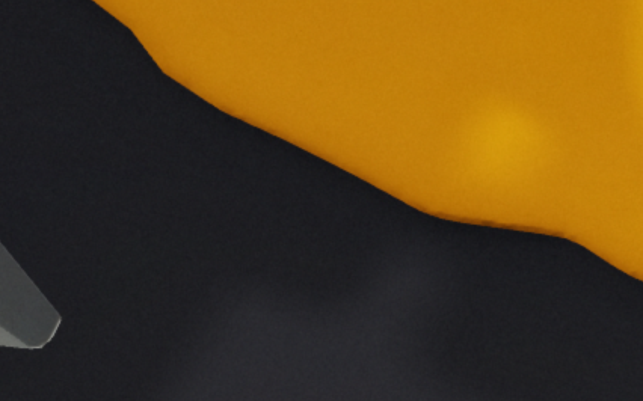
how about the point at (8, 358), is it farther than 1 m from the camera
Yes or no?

No.

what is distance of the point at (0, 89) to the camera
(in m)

0.485

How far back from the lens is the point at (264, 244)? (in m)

0.474

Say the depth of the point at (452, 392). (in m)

0.464

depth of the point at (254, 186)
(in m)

0.479

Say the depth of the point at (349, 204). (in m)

0.478

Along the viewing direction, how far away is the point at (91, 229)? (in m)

0.475

